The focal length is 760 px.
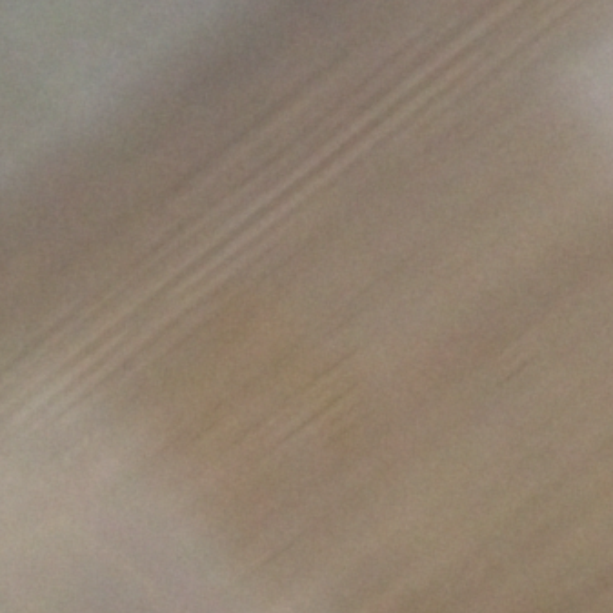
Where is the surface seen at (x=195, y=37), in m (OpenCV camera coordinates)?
(-0.029, -0.071, 0.194)

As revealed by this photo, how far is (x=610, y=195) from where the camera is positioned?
21.0cm

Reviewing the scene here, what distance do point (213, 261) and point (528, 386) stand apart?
95 mm

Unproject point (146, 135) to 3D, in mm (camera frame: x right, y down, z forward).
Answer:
(-43, -45, 197)

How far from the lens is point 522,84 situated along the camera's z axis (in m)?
0.203

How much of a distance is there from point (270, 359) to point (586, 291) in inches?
3.55

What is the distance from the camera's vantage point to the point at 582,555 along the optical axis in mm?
227

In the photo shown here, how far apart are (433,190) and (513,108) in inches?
1.20

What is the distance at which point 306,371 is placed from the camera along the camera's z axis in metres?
0.211

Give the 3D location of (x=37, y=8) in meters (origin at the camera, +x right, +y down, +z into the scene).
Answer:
(-0.070, -0.077, 0.189)

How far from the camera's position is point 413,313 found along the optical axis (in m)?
0.211

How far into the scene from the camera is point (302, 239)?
0.205 m

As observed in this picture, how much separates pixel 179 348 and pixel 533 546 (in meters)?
0.118

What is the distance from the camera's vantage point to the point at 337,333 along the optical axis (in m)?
0.210

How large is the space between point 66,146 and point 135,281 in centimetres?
4.0

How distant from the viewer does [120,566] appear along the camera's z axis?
0.216 metres

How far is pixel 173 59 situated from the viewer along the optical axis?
0.637ft
